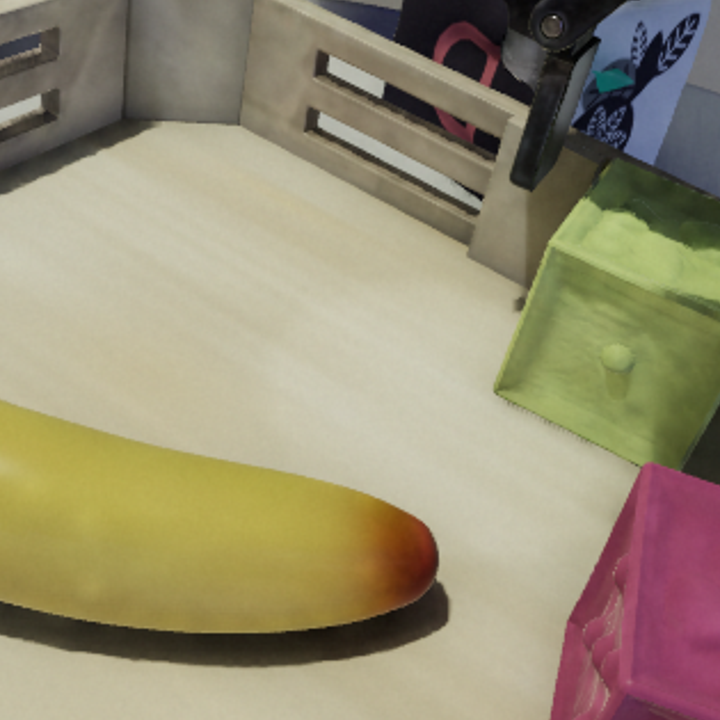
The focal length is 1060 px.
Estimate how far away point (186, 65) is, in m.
0.350
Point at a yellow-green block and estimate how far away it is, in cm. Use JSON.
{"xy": [691, 291], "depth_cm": 25.6}
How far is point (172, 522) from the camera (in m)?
0.193
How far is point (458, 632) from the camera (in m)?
0.227
